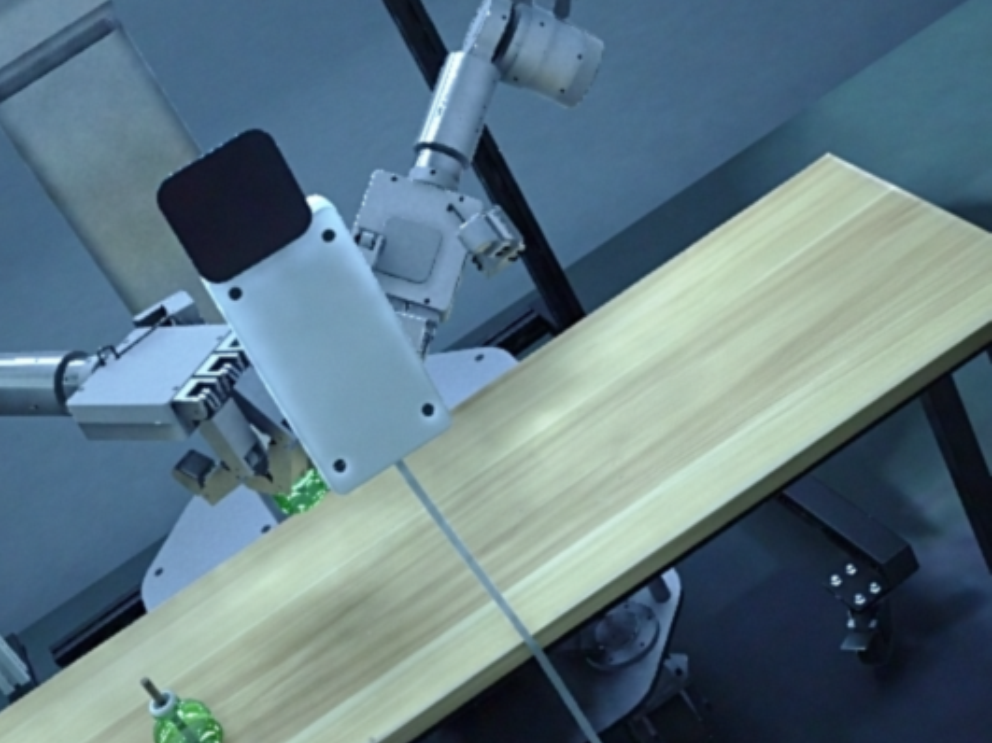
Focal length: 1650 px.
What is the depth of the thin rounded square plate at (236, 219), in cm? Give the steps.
Actual size: about 7.6 cm
Opposite edges: (178, 240), (291, 173)
Size in the image = sqrt((291 - 178)^2 + (240 - 173)^2) = 131 px
Distance from the camera = focal length * actual size / size in the image = 1650 * 7.6 / 131 = 95.7 cm
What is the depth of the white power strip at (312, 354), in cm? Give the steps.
Actual size: about 9.2 cm
Opposite edges: (263, 384), (391, 307)
Size in the image = sqrt((391 - 263)^2 + (384 - 307)^2) = 149 px
Distance from the camera = focal length * actual size / size in the image = 1650 * 9.2 / 149 = 101.9 cm
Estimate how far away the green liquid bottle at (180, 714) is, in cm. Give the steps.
Actual size: about 4.2 cm
Opposite edges: (153, 736), (199, 700)
Size in the image = sqrt((199 - 153)^2 + (736 - 700)^2) = 58 px
Distance from the camera = focal length * actual size / size in the image = 1650 * 4.2 / 58 = 119.5 cm
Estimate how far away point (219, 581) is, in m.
1.387
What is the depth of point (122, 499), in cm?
296.0
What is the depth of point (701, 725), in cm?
177.0
